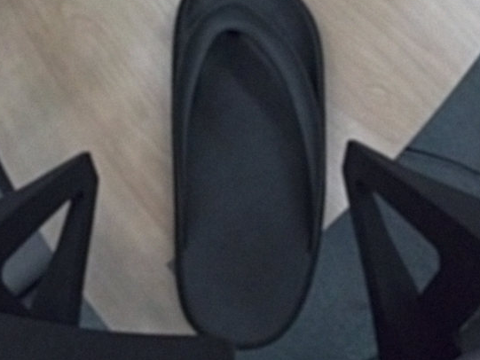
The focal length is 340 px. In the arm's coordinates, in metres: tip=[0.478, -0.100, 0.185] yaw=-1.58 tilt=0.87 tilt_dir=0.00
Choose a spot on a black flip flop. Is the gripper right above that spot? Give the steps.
Black flip flop: pixel (252, 208)
Going straight down, the gripper lands at: (224, 188)
Error right in the picture ≈ 0.017 m
Error up in the picture ≈ -0.014 m
Picture right, in the arm's axes = (cos(yaw), sin(yaw)) = (cos(-1.58), sin(-1.58)) = (-0.009, -1.000)
Picture up, in the arm's axes = (-sin(yaw), cos(yaw)) = (1.000, -0.009)
Move = error right · picture right + error up · picture up = 0.017 · (-0.009, -1.000) + (-0.014) · (1.000, -0.009) = (-0.014, -0.017) m
Goal = tip + move = (0.478, -0.100) + (-0.014, -0.017) = (0.464, -0.117) m
Distance to move = √((-0.014)² + (-0.017)²) = 0.022 m
Lined up (within 0.02 m)? 0.022 ≥ 0.02, so no
